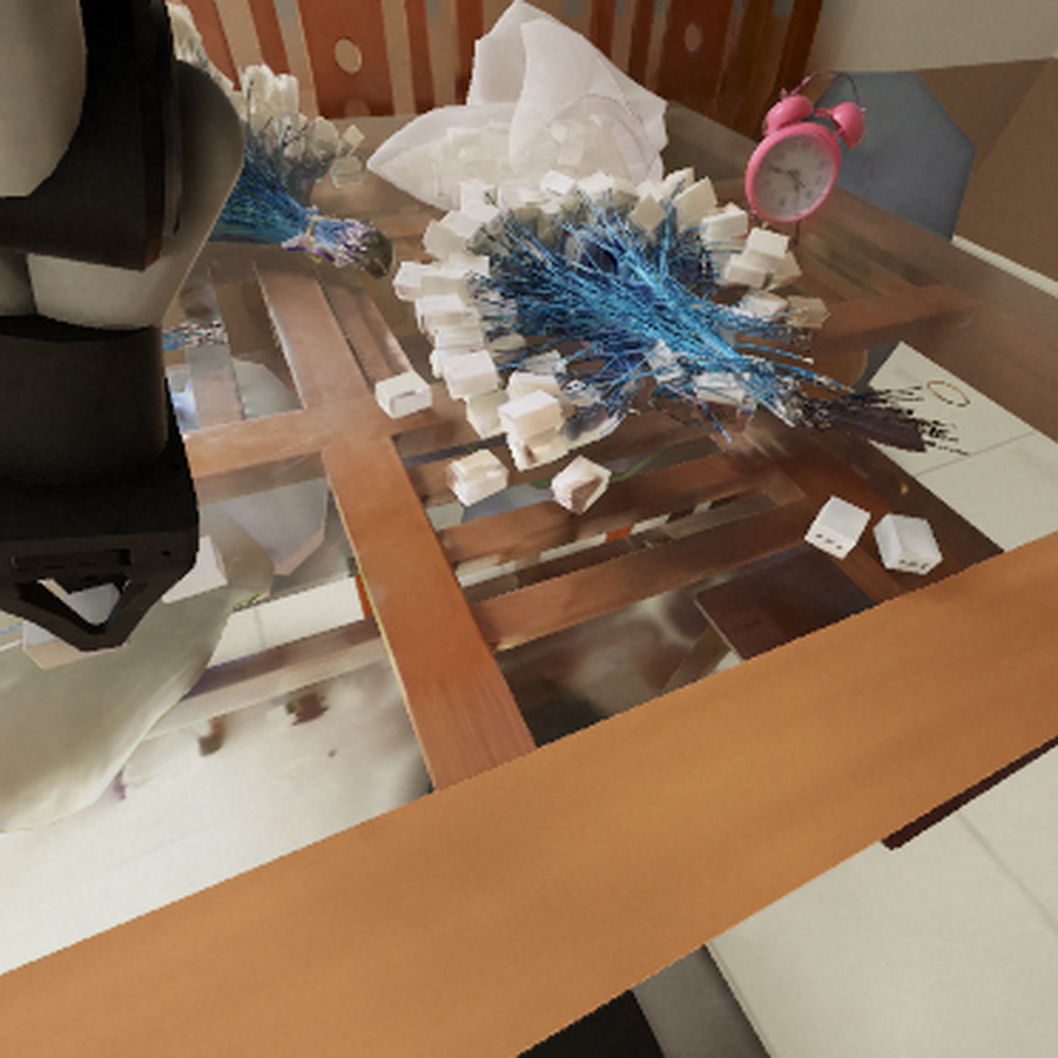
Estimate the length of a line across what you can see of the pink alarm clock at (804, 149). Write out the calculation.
True size ≈ 9.2 cm
Opposite edges: (762, 125), (838, 169)
Size in pixels = √((838 - 762)² + (169 - 125)²) = 88 px
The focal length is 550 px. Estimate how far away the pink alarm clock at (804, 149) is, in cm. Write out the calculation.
Distance from the camera = focal length · true size / size in pixels = 550 · 9.2 / 88 = 57.5 cm
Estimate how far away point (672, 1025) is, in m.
0.72
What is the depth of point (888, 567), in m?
0.34
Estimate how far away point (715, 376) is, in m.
0.40
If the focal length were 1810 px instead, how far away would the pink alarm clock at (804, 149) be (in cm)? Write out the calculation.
Distance from the camera = focal length · true size / size in pixels = 1810 · 9.2 / 88 = 189.2 cm
